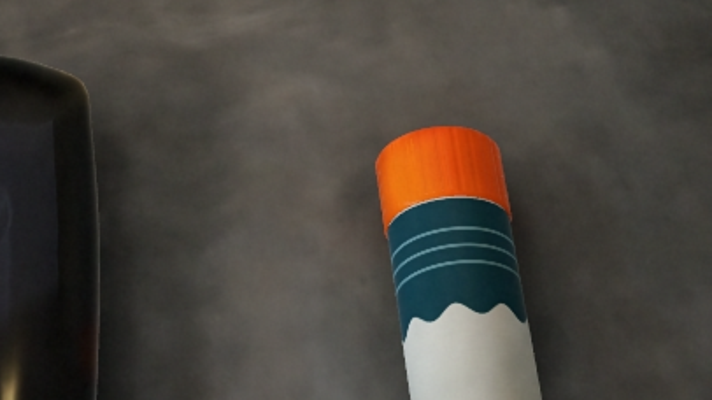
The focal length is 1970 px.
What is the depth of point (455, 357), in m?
0.397
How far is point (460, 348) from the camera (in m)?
0.398
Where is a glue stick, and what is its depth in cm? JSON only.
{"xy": [444, 202], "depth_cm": 41.5}
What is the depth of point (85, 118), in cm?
45.2
